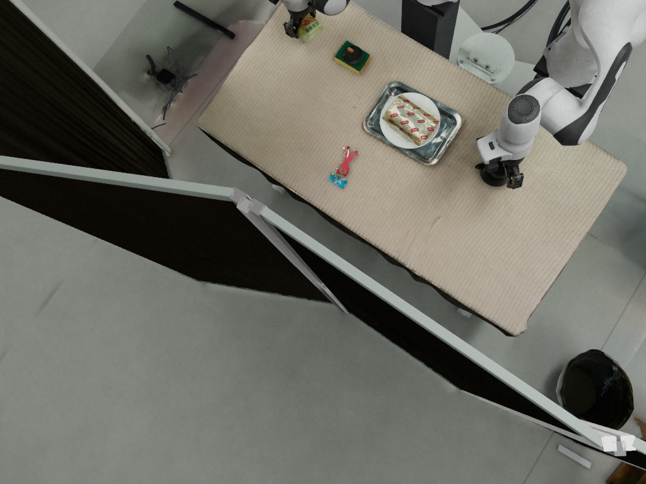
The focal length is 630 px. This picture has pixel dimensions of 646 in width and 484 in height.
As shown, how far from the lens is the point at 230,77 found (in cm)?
203.7

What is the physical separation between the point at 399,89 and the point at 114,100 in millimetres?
1031

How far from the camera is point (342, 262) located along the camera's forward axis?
0.859m

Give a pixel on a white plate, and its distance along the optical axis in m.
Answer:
[403,142], 1.922 m

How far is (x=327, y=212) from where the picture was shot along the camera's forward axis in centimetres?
191.8

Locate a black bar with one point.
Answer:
(190, 12)

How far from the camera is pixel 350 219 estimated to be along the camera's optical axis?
1906 millimetres

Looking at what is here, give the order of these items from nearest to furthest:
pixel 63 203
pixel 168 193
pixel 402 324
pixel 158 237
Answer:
1. pixel 168 193
2. pixel 402 324
3. pixel 63 203
4. pixel 158 237

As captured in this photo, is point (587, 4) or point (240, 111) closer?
point (587, 4)

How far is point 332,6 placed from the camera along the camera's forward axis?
1677mm

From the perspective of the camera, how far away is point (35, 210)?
1.386m

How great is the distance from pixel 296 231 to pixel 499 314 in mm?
1103

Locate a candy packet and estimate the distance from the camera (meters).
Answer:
[349, 159], 1.928 meters

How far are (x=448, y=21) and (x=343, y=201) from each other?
76.2cm

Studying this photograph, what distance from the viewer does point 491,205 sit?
6.127ft

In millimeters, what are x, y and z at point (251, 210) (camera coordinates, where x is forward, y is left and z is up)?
(887, 101, 45)

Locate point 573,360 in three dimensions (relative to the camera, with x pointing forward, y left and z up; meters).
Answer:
(2.217, -0.886, -0.419)

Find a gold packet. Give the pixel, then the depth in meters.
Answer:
(420, 129), 1.895 meters

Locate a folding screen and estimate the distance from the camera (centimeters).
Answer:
(187, 228), 128.0 centimeters

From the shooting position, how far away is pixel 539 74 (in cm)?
193.0

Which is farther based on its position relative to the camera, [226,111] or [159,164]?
[159,164]

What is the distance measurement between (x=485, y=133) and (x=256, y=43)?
796 mm
